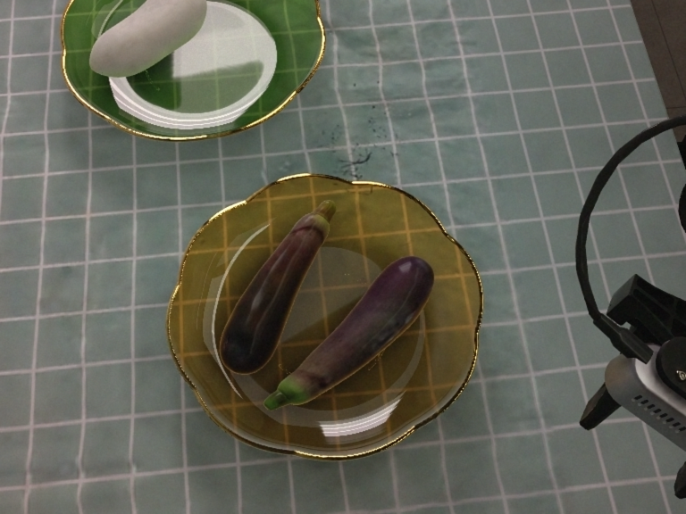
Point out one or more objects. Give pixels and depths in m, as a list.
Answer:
- purple eggplant (401, 284): 0.722 m

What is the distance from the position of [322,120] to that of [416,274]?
212 mm

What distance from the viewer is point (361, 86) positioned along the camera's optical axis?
0.884 metres

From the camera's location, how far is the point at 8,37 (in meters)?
0.911

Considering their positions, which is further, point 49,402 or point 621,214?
point 621,214

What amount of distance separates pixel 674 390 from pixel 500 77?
546 millimetres

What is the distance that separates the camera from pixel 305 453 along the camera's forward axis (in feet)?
2.212

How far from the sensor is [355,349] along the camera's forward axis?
707mm

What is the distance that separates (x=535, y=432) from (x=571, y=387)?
0.049m

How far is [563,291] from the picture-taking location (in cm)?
78.0

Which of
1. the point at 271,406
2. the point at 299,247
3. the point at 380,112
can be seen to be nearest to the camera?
the point at 271,406

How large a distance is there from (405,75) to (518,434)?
0.362 m

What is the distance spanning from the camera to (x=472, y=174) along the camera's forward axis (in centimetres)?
83.6

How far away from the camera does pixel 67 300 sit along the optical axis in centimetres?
77.5

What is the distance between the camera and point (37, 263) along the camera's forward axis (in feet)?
2.596

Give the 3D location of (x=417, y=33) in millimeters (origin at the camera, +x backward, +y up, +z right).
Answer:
(-915, 220, 73)

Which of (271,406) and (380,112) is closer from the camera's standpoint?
(271,406)

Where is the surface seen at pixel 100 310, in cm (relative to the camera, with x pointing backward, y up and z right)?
(-77.1, -4.4, -20.1)
